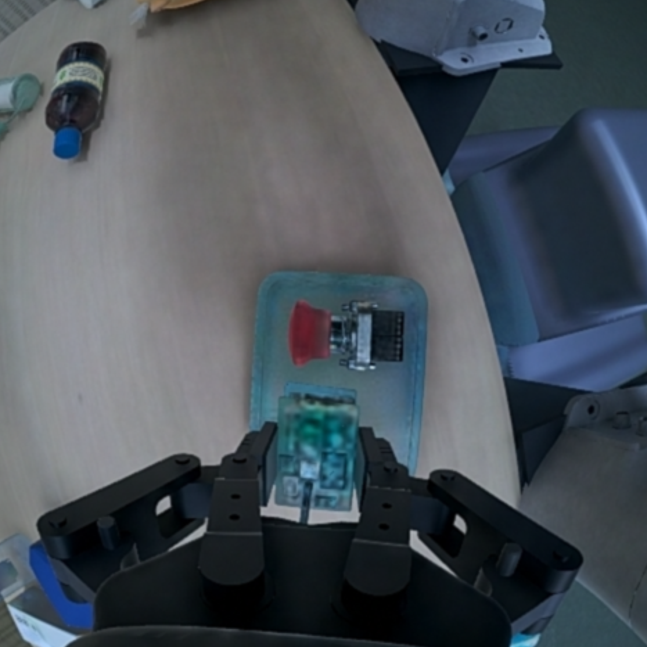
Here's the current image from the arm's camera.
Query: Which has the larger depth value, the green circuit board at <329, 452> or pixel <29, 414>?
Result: pixel <29, 414>
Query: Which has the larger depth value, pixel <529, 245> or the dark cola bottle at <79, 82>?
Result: pixel <529, 245>
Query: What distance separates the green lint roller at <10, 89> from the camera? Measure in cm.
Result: about 25.9 cm
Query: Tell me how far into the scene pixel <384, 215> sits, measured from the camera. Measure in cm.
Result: about 26.8 cm
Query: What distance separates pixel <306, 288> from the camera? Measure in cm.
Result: about 23.5 cm
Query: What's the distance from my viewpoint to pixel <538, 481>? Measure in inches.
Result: about 9.1 in
